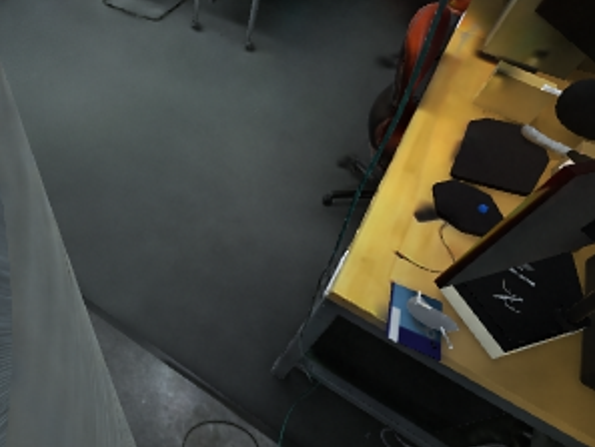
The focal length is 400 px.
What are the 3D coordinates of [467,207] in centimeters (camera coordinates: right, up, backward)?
(50.5, 5.7, -151.9)

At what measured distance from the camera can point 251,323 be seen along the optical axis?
6.216 ft

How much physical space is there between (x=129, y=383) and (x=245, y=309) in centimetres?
61.8

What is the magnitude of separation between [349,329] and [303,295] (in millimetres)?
645

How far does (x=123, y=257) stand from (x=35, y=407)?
6.795ft

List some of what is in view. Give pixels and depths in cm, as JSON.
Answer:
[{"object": "flat blue box", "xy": [423, 329], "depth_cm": 120.5}, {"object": "flat black polygonal slab", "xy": [473, 207], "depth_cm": 152.7}]

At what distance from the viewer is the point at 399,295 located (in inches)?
49.10

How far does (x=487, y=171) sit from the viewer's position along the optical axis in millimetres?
1659

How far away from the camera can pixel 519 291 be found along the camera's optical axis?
1.292m

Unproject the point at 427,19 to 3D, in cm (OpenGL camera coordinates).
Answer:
(46.6, 82.3, -179.3)

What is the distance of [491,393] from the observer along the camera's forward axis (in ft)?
3.986

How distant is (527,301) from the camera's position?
1.278m

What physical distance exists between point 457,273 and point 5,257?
0.962m

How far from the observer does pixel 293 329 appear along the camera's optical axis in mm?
1944

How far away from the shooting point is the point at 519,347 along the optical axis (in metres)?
1.201
